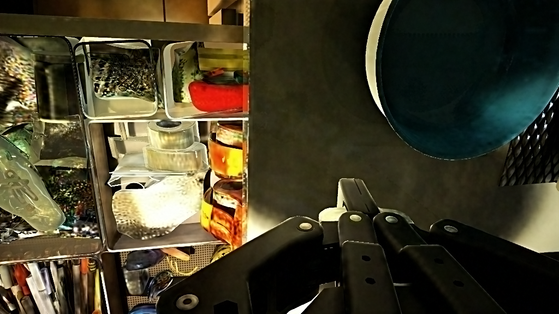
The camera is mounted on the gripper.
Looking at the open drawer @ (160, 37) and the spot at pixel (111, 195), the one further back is the spot at pixel (111, 195).
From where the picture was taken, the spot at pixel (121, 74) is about 33 centimeters away.
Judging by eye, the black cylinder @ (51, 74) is 31 centimeters from the camera.
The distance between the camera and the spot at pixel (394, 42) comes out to 20 centimeters.
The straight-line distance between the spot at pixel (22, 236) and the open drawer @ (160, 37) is 30 centimeters.
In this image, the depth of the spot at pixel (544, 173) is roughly 27 centimeters.
